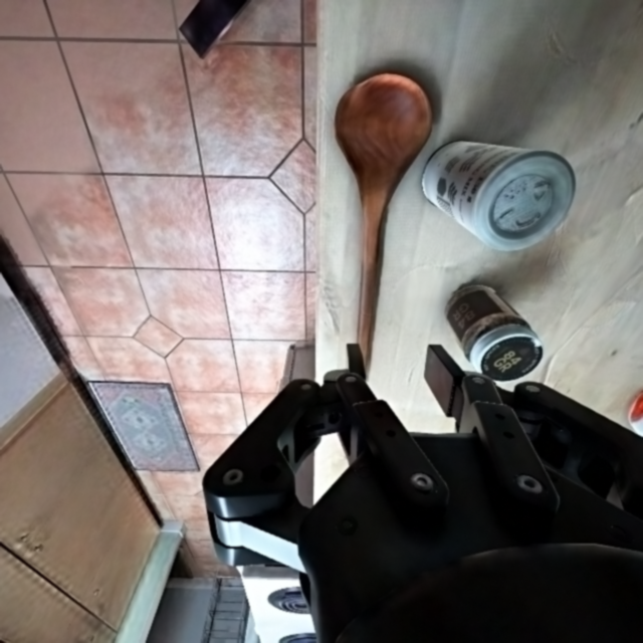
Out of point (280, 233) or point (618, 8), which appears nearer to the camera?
point (618, 8)

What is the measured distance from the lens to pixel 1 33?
2.976ft

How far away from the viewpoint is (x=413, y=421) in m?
0.418

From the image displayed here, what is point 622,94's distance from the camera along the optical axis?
22.2 centimetres

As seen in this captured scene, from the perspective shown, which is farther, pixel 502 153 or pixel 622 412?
pixel 622 412

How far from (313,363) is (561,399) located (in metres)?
1.246

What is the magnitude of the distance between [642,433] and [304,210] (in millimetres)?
1065

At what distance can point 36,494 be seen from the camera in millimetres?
1375

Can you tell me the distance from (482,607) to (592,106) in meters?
0.325

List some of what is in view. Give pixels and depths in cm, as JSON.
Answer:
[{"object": "brown wooden spoon", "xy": [388, 102], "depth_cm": 22.2}, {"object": "spice jar", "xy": [481, 302], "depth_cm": 27.4}, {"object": "white shaker bottle", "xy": [499, 211], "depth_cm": 16.4}]

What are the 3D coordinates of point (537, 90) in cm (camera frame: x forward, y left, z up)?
(22.2, -15.6, 16.7)

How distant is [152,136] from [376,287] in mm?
1133

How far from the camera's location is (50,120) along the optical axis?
40.22 inches

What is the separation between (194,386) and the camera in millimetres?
1674

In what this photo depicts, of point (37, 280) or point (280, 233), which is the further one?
point (37, 280)

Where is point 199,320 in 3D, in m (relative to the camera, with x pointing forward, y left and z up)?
(1.442, 0.575, 0.002)

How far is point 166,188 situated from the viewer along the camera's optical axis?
1129 mm

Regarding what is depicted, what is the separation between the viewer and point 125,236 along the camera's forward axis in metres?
1.230
